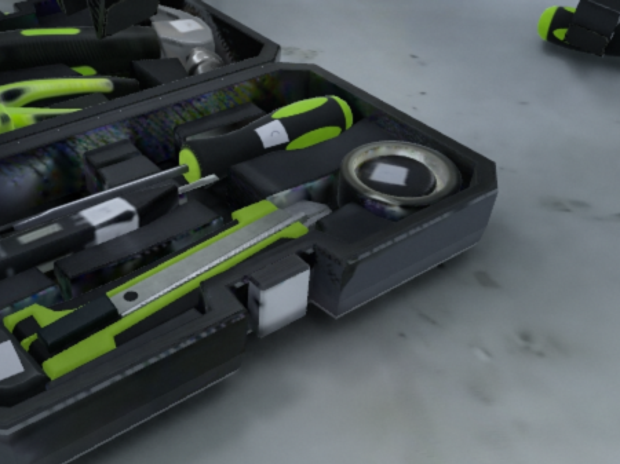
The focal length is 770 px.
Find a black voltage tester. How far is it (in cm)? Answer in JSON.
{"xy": [106, 220], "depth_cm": 30.9}
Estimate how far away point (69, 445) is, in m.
0.25
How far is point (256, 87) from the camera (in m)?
0.41
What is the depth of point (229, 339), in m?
0.27
